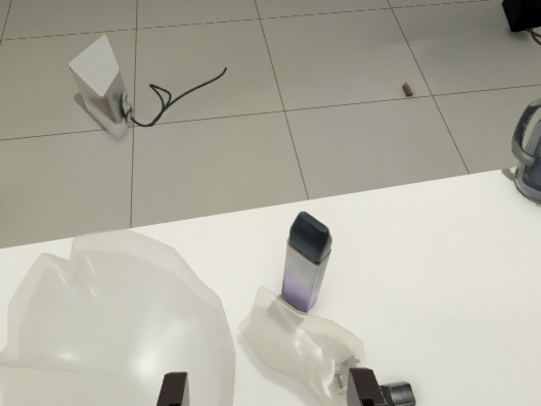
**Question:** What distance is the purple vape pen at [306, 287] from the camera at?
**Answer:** I'd say 29.0 centimeters.

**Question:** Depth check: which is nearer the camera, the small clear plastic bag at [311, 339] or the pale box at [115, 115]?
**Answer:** the small clear plastic bag

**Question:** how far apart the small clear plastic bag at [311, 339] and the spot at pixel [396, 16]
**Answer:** roughly 162.9 centimeters

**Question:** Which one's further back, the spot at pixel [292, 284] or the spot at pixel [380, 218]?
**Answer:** I think the spot at pixel [380, 218].

